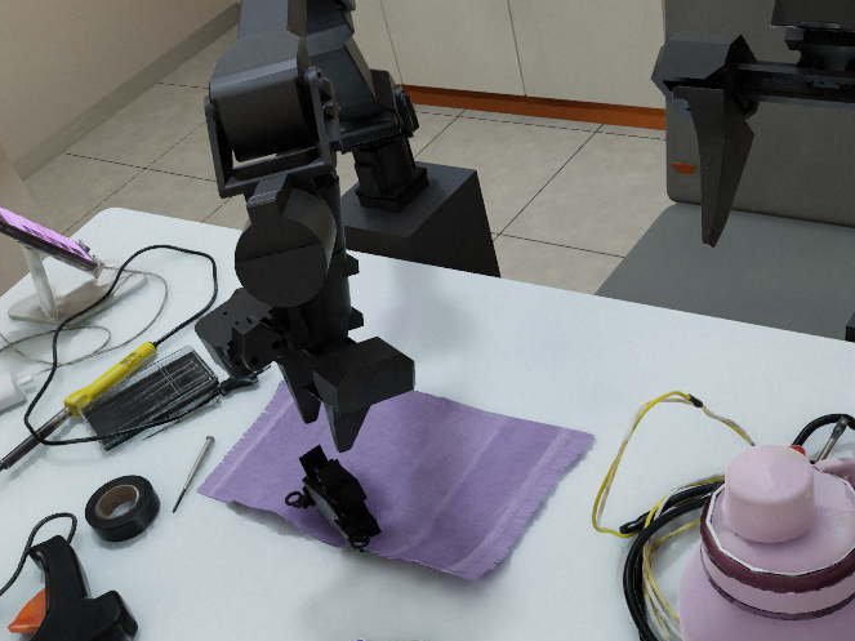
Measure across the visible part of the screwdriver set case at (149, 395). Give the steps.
True size ≈ 13.3 cm
Opposite edges: (90, 430), (206, 363)
Size in the image = √((206 − 90)² + (430 − 363)²) = 134 px
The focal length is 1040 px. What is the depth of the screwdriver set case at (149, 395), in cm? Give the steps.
Distance = focal length × true size ÷ size in the image = 1040 × 13.3 ÷ 134 = 103.2 cm
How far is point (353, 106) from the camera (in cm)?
107.2
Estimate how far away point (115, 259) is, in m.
1.279
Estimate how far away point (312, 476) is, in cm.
84.5
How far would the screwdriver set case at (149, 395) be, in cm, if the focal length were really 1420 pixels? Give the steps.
Distance = focal length × true size ÷ size in the image = 1420 × 13.3 ÷ 134 = 140.9 cm
